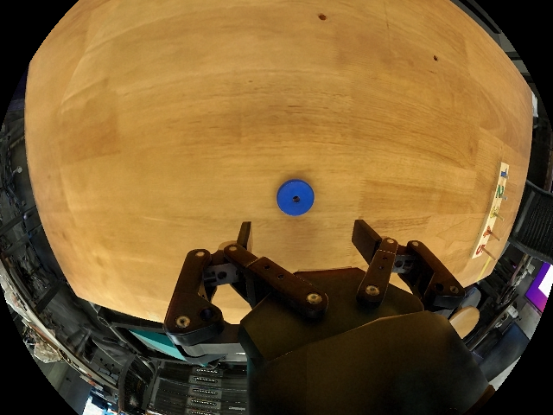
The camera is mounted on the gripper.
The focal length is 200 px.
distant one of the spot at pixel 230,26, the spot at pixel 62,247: spot at pixel 62,247
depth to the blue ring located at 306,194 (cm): 19.3
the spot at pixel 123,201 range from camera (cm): 19.3
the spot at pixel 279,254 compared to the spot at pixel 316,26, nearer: spot at pixel 316,26
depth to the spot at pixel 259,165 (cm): 19.0
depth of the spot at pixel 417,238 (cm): 24.1
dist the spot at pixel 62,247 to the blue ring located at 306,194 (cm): 45.3
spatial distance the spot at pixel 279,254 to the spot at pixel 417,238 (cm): 20.9
